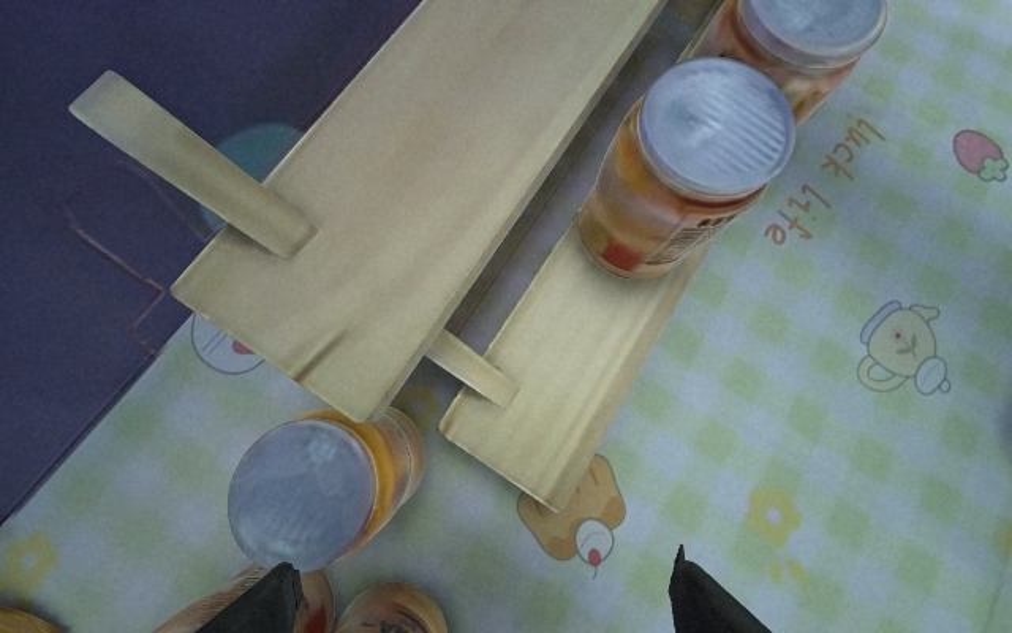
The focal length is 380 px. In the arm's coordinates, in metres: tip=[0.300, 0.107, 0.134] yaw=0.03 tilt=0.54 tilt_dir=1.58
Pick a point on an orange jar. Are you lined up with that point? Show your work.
Orange jar: pixel (638, 216)
Where the gripper would land: (493, 466)
Offset right in the image ≈ 0.058 m
Offset up in the image ≈ 0.117 m
Image right, in the arm's axes = (cos(yaw), sin(yaw)) = (cos(0.03), sin(0.03)) = (1.000, 0.030)
Image up, in the arm's axes = (-sin(yaw), cos(yaw)) = (-0.030, 1.000)
Move = offset right × image right + offset up × image up = 0.058 × (1.000, 0.030) + 0.117 × (-0.030, 1.000) = (0.054, 0.119) m
Target = tip + move = (0.300, 0.107) + (0.054, 0.119) = (0.354, 0.226) m
Distance to move = √(0.054² + 0.119²) = 0.131 m
Lined up (within 0.02 m)? 0.131 ≥ 0.02, so no
